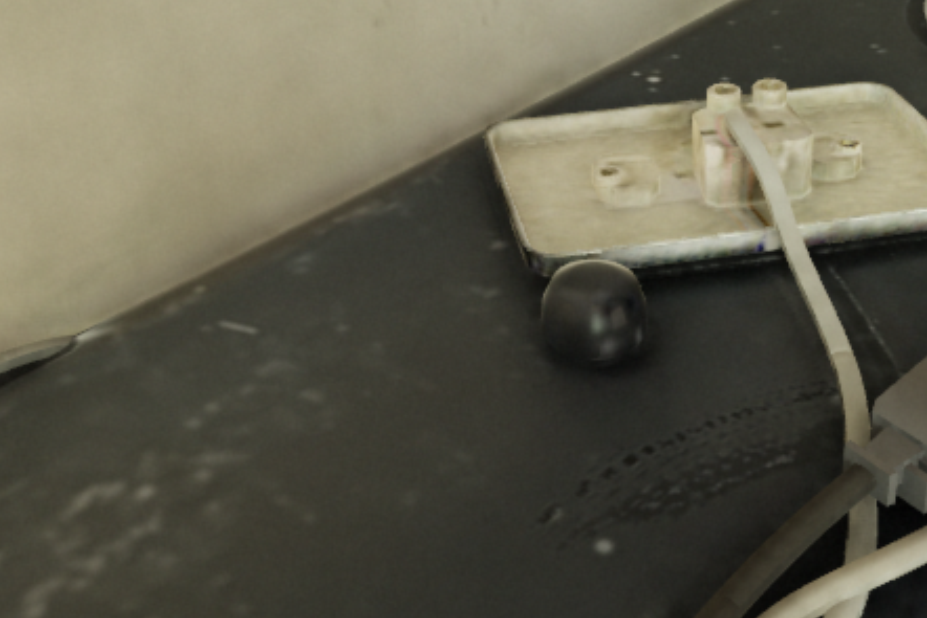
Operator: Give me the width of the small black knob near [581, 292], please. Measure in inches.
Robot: 0.9 in.
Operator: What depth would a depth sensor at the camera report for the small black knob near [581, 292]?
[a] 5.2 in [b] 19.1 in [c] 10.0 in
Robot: c
